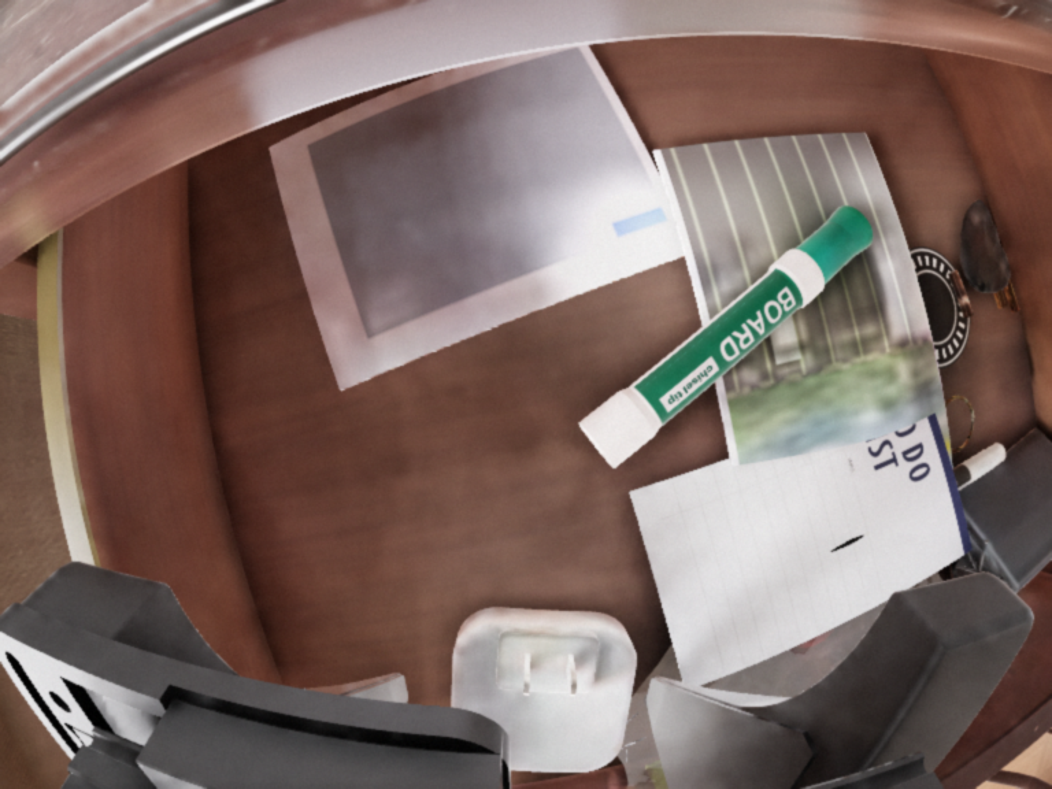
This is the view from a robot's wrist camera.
viewer distance to the marker at (x=996, y=451) = 16 cm
